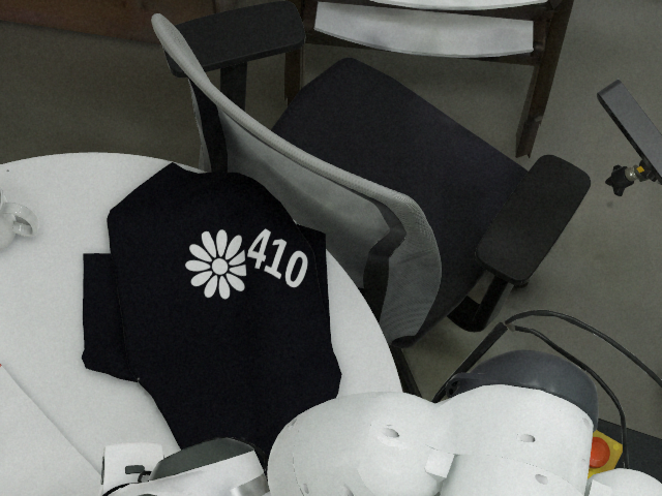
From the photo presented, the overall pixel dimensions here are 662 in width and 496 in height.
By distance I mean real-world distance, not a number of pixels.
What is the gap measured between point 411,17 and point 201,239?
813 millimetres

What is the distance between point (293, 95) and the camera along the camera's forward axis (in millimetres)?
2559

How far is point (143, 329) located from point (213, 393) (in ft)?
0.432

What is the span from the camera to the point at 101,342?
1.716m

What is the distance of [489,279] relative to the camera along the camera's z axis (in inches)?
102.40

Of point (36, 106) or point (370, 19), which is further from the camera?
point (36, 106)

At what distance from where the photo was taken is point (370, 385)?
5.643ft

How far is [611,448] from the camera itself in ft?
5.340

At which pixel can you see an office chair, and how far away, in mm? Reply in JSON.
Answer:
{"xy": [370, 136], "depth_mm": 2202}

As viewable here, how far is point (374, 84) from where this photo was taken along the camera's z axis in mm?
2240

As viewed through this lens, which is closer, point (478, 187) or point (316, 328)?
point (316, 328)

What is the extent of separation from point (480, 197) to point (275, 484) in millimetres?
1154

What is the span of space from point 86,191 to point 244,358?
35.4cm

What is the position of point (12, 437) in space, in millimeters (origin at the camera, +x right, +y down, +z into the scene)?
(-425, 254, 1670)

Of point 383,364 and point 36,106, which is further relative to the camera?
point 36,106

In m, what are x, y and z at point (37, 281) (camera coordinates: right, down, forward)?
(-0.416, 0.048, 1.772)

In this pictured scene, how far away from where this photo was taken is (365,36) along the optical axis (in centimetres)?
233.8

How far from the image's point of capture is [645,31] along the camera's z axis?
2870mm
